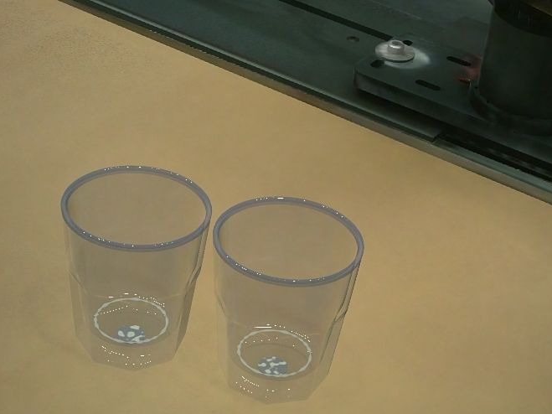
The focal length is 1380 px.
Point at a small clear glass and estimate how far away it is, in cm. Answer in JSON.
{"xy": [163, 225], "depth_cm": 62.1}
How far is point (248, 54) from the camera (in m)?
0.852
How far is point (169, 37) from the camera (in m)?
0.867
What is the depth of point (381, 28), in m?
0.893
